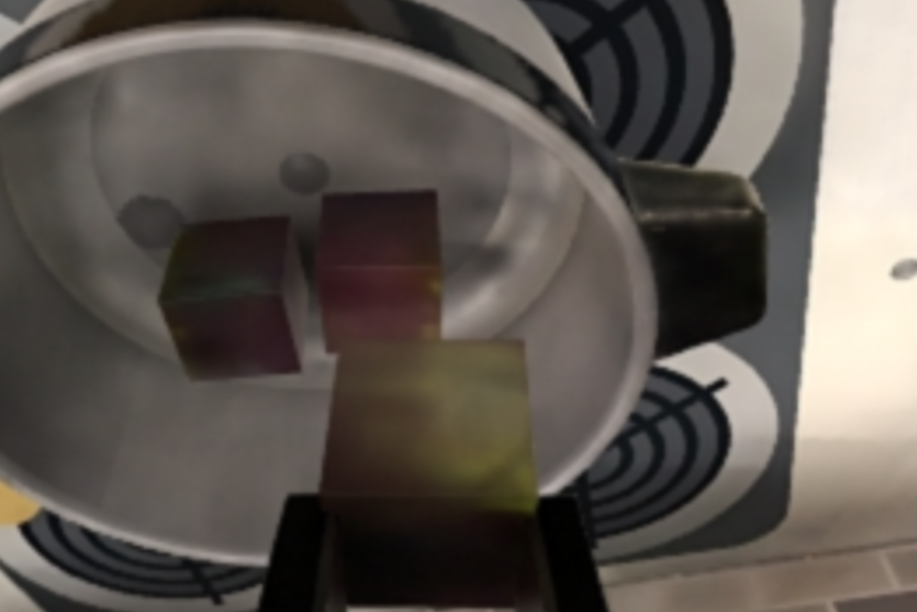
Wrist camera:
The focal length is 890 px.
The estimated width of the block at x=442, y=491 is 1 inch.
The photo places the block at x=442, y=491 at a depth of 4 inches.
